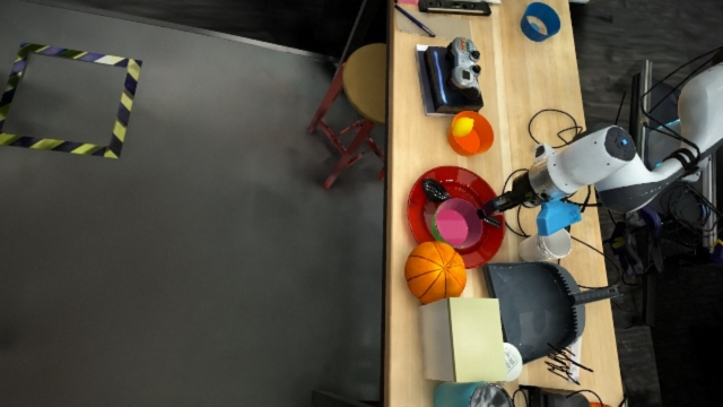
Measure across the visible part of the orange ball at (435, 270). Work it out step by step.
Real size ~ 12.8 cm
Opposite edges: (405, 277), (464, 264)
Apparent size = sqrt((464 - 405)**2 + (277 - 264)**2) = 60 px
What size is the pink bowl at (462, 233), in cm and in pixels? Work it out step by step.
Real size ~ 11.9 cm
Opposite edges: (446, 200), (469, 246)
Apparent size = sqrt((469 - 446)**2 + (246 - 200)**2) = 51 px
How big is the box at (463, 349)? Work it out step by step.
Real size ~ 15.5 cm
Opposite edges: (460, 297), (465, 382)
Apparent size = sqrt((465 - 460)**2 + (382 - 297)**2) = 85 px
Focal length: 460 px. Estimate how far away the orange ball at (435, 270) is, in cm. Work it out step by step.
Distance = focal length * real size / apparent size = 460 * 12.8 / 60 = 98.1 cm
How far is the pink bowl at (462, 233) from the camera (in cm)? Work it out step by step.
Distance = focal length * real size / apparent size = 460 * 11.9 / 51 = 107.3 cm
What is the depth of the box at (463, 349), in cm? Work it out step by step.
Distance = focal length * real size / apparent size = 460 * 15.5 / 85 = 83.9 cm
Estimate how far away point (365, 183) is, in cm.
218.8
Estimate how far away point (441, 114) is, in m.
1.22
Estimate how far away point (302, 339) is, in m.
1.88
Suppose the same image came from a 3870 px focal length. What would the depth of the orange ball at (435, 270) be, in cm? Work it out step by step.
Distance = focal length * real size / apparent size = 3870 * 12.8 / 60 = 825.6 cm
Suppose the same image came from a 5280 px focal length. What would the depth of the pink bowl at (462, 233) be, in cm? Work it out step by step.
Distance = focal length * real size / apparent size = 5280 * 11.9 / 51 = 1232.0 cm
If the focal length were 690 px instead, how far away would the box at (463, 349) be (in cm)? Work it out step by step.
Distance = focal length * real size / apparent size = 690 * 15.5 / 85 = 125.8 cm
